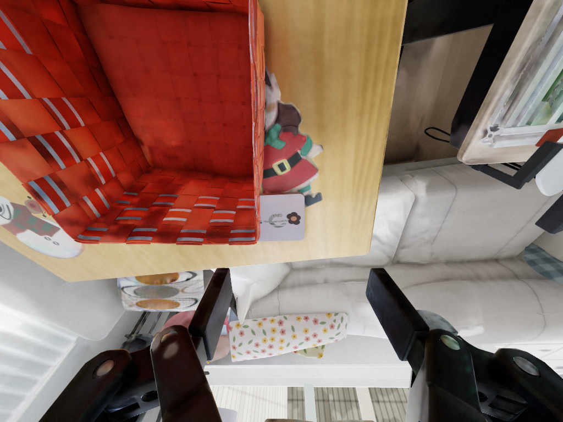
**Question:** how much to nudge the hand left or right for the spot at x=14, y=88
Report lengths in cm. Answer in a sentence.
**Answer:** Seen from the wrist camera, the spot at x=14, y=88 is offset from the fingertips by 14.4 cm to the left.

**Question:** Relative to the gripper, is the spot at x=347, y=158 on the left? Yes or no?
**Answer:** no

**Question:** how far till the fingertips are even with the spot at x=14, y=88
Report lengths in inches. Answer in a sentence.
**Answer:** The axial distance from the jaws to the spot at x=14, y=88 is 0.4 in.

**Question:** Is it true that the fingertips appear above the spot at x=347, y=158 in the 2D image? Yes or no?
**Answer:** No.

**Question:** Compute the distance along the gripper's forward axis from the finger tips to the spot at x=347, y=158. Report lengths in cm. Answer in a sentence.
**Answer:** Projected onto the approach axis, the distance from the fingertips to the spot at x=347, y=158 comes to 7.8 cm.

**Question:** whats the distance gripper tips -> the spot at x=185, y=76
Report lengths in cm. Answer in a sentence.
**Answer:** Distance from the claw tips to the spot at x=185, y=76 is estimated at 15.7 cm.

